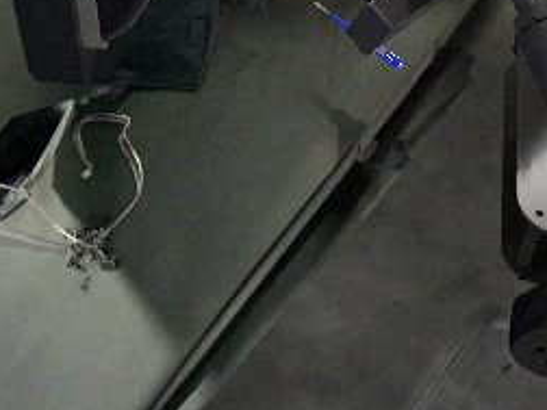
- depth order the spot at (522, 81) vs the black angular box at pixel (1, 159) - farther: spot at (522, 81)
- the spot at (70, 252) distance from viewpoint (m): 1.55
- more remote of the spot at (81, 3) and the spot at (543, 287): spot at (543, 287)
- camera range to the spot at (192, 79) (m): 1.71
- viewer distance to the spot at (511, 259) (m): 1.97
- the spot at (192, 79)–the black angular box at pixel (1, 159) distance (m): 0.29
